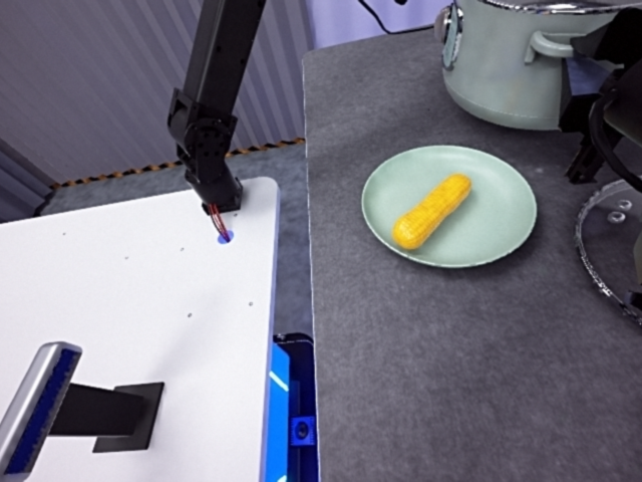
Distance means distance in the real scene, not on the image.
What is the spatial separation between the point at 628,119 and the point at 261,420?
373 millimetres

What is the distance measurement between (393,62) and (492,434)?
2.222ft

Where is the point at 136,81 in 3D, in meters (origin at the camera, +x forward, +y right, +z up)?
(1.463, -0.952, 0.820)

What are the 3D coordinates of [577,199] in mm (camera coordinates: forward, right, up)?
(345, 315, 51)

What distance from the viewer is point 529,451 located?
0.223 meters

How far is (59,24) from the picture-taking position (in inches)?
49.48

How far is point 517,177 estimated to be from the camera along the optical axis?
1.151 ft

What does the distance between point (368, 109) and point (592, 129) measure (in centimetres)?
40.3

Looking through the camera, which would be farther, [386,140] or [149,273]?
[386,140]

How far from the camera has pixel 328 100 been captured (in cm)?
58.0

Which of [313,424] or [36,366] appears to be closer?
[36,366]

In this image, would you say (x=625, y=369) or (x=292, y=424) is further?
(x=292, y=424)

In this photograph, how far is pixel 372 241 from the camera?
0.363 metres

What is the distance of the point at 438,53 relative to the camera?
2.000 ft

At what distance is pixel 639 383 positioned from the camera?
0.234 meters

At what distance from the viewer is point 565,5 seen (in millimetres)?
392

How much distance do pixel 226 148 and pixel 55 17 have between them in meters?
1.577
